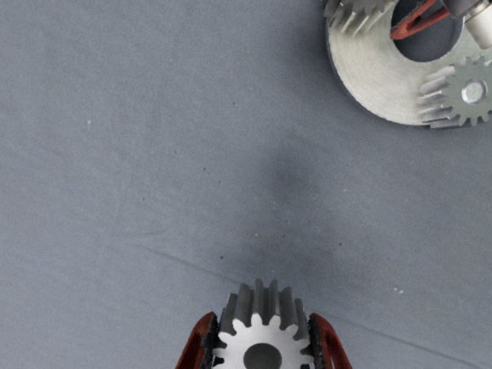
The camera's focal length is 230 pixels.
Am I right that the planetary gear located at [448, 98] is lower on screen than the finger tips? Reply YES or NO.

NO

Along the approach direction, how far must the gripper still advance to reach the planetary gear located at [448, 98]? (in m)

0.073

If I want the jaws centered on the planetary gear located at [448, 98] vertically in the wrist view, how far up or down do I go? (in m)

up: 0.102

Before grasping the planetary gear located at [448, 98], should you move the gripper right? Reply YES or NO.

YES

